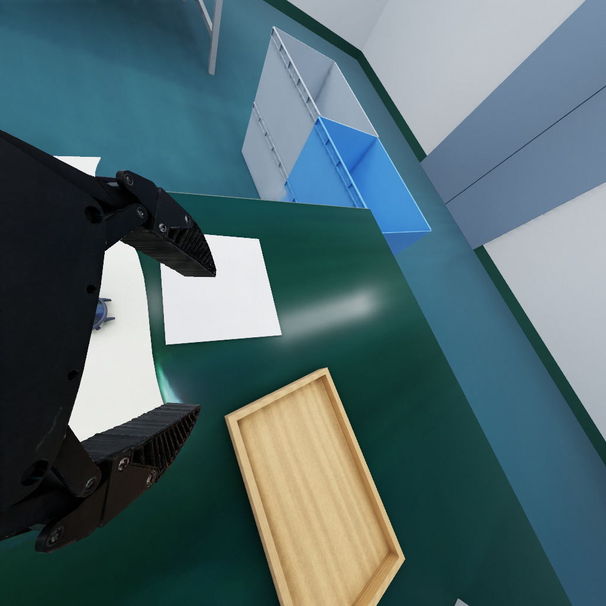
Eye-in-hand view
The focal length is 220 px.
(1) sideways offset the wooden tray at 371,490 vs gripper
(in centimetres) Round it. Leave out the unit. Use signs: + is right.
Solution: +17
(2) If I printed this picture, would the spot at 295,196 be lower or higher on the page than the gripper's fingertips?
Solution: higher
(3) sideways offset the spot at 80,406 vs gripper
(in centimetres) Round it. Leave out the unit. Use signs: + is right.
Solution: -14
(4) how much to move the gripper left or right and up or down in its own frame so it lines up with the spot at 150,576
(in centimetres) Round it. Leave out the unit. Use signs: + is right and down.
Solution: (-6, +22)
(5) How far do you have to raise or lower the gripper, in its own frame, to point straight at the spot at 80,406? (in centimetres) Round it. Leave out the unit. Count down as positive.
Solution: +7
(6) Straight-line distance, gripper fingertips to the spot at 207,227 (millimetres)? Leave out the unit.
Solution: 255
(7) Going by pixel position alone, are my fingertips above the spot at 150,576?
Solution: yes
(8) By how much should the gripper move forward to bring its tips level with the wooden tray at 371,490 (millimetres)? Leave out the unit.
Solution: 178
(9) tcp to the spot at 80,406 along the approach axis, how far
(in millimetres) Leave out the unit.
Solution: 44
